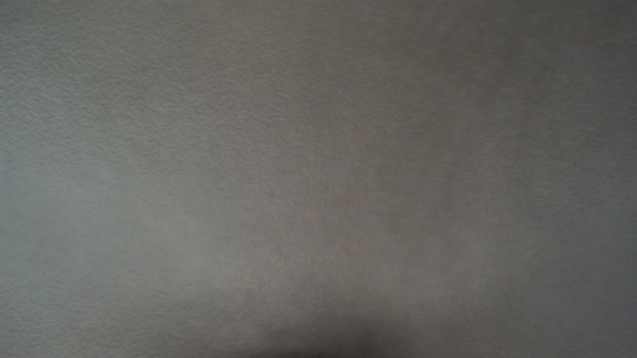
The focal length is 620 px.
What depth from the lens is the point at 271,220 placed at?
164mm

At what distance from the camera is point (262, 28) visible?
16.1cm

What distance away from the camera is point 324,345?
0.17 meters

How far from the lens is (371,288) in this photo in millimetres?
165

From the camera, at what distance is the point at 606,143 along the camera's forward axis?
16.1 centimetres

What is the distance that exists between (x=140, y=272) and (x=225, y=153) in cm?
3.9

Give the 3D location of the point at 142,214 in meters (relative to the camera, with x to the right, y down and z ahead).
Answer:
(-0.047, 0.009, 0.165)

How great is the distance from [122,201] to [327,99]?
0.06 metres

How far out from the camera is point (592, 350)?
0.542 ft

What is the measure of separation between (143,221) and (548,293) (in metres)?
0.11

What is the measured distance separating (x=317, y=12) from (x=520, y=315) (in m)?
0.10

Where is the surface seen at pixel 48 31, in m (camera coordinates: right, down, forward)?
(-0.071, -0.039, 0.162)

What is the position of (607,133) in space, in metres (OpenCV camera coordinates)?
(0.075, -0.012, 0.161)

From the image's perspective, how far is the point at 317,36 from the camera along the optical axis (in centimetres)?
16.1

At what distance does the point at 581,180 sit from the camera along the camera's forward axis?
162mm

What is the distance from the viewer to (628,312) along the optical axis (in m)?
0.16

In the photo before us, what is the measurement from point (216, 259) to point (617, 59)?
11.7 cm

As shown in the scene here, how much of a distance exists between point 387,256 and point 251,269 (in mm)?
36
